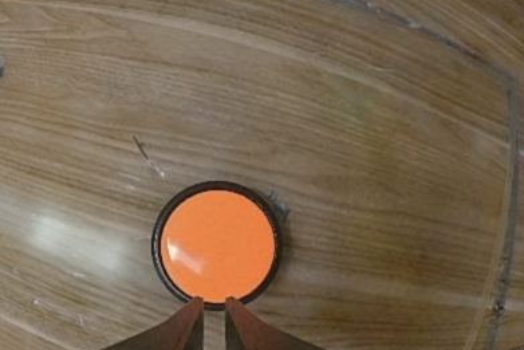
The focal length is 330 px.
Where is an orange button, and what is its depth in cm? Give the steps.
Position in the image: (228, 239)
Edges: (151, 246), (282, 246)
Size in pixels = 282 - 151 = 131 px
Real size ≈ 8.5 cm
Depth = focal length · real size / size in pixels = 330 · 8.5 / 131 = 21.4 cm
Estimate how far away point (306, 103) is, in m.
0.265
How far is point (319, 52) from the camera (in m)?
0.276
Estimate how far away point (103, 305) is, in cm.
22.6
